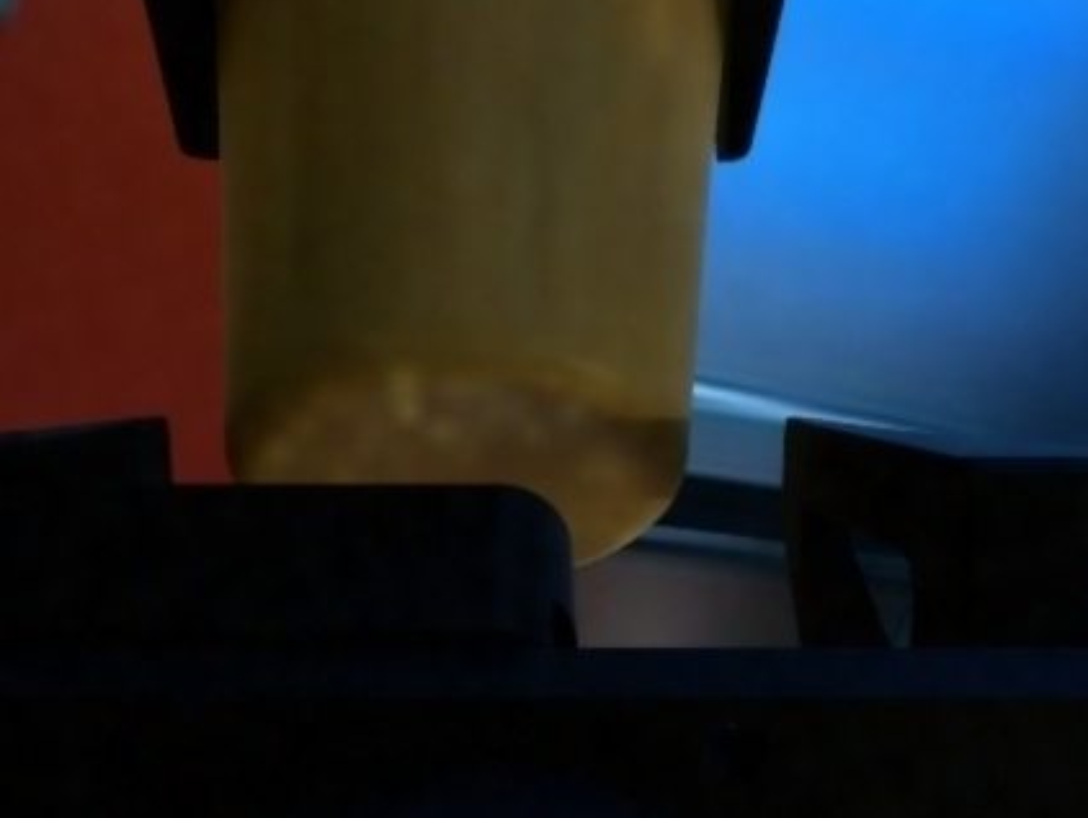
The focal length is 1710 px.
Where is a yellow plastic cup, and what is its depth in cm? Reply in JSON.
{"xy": [475, 316], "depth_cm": 18.4}
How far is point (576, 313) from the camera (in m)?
0.188
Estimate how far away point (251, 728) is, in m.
0.109
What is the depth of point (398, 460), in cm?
19.9
